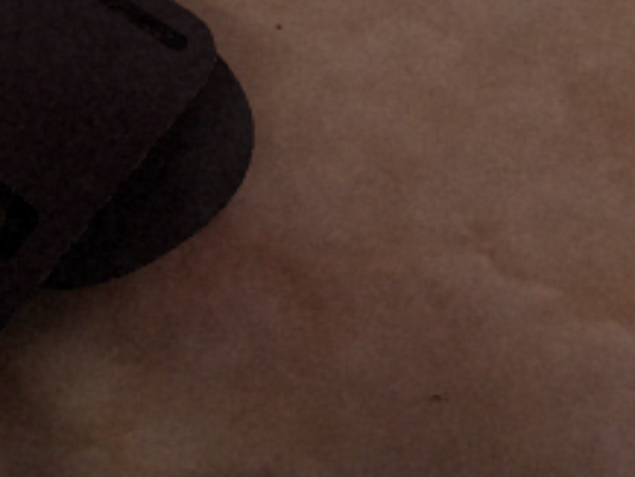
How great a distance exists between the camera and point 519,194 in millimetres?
199

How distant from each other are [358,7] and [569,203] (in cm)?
7.4

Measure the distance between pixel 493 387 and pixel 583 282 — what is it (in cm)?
3.4

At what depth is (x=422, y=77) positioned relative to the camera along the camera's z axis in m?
0.211

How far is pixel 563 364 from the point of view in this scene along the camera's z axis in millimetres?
182

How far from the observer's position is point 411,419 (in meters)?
0.171

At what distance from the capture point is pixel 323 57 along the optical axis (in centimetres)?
21.0

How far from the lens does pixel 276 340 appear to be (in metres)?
0.174

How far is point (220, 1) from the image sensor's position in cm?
21.4

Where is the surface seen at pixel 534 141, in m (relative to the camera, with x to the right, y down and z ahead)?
(0.050, -0.024, 0.206)

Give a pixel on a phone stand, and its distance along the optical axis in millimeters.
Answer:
(118, 100), 163 millimeters

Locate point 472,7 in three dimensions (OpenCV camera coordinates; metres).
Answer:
(0.039, -0.062, 0.223)

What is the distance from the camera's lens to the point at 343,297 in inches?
7.13
